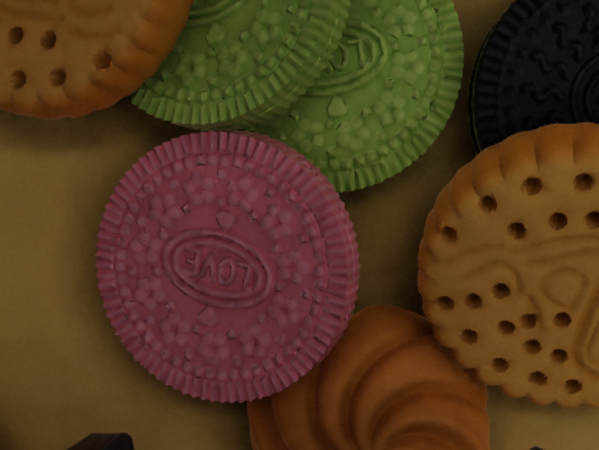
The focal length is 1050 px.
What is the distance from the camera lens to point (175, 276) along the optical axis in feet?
0.573

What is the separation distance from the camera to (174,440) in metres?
0.186

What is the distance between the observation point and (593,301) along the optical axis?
16.0 centimetres

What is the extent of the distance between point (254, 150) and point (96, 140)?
34 mm

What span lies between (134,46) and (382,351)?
0.205ft

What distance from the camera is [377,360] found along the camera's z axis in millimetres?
171

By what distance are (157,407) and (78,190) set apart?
0.041 metres

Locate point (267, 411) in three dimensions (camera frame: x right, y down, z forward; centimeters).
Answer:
(-0.5, 3.1, 17.6)

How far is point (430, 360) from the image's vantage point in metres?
0.171

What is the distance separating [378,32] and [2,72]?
60mm

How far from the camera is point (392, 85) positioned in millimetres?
174

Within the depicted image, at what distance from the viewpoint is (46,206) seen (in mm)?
186

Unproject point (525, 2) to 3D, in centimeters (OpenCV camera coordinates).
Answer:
(3.6, -3.5, 16.6)

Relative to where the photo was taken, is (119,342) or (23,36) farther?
(119,342)

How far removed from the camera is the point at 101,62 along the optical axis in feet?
0.533
